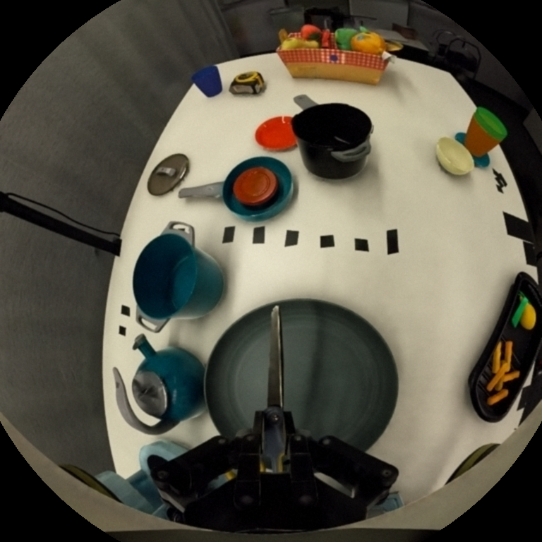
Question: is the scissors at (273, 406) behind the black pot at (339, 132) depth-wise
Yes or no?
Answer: No

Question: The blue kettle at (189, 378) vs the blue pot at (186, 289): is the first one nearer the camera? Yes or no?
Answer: Yes

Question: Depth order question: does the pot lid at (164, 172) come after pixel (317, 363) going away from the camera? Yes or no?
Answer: Yes

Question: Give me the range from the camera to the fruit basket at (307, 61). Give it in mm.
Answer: 325 millimeters

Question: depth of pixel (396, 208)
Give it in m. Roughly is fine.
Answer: 0.28 meters

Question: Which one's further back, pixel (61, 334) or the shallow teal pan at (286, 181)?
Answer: Pixel (61, 334)

